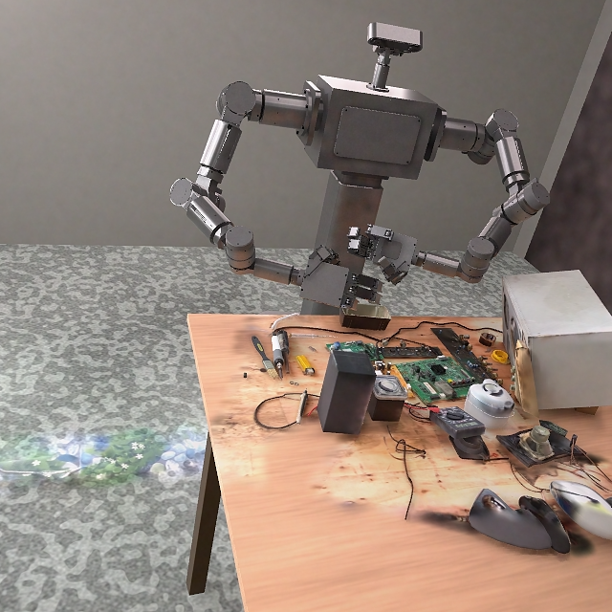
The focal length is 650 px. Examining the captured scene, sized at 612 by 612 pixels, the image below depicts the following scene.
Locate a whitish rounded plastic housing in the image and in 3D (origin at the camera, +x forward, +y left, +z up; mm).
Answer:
[485,397], at (1456, -404, -206)

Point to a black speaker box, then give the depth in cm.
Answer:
[335, 409], 132.5 cm

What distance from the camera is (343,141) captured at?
1.804m

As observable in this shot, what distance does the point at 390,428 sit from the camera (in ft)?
4.604

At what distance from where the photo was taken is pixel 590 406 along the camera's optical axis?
5.226ft

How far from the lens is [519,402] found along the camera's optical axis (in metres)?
1.538

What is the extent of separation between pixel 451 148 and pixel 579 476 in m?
1.027

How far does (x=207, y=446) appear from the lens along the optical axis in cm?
159.5

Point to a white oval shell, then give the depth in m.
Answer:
(600, 523), 1.188 m

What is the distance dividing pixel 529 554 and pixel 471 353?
2.207ft

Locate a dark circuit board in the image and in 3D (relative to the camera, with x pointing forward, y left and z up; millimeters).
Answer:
[465, 347], at (1772, -437, -114)

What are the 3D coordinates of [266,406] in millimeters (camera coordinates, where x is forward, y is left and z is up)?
(1389, 85, -217)

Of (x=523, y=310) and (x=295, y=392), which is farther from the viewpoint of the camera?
(x=523, y=310)

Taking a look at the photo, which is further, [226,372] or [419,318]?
[419,318]

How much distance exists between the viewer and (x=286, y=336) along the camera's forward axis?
1.614 meters

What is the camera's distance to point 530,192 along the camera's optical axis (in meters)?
1.752

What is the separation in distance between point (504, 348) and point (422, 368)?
12.85 inches

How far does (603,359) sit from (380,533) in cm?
70.2

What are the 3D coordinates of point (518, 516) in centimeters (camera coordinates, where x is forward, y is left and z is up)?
(120.3, -39.7, -39.3)

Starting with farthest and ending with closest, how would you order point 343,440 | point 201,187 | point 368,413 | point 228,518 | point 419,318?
point 419,318 > point 201,187 > point 368,413 > point 343,440 > point 228,518

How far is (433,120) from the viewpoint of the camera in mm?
1833

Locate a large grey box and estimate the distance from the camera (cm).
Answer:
(548,335), 146.3 cm
